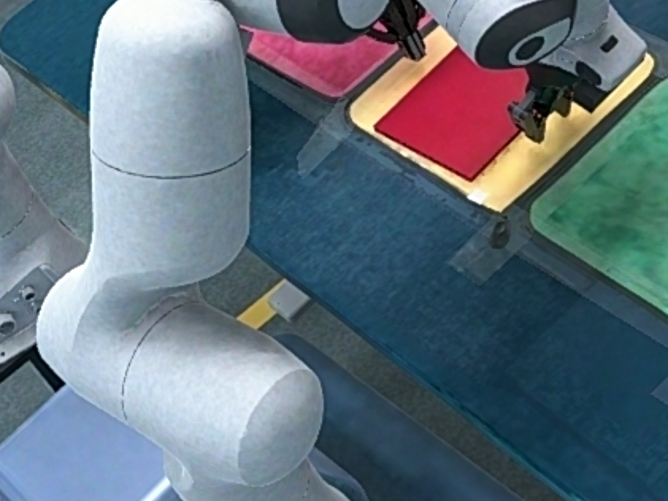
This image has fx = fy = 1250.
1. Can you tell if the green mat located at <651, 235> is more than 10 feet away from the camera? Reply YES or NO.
NO
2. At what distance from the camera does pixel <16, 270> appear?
4.6 feet
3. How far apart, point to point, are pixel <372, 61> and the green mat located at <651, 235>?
1.5 feet
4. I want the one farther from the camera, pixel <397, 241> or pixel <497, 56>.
pixel <397, 241>
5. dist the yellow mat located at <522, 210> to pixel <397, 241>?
0.5 feet
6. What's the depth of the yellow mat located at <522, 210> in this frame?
4.6 feet
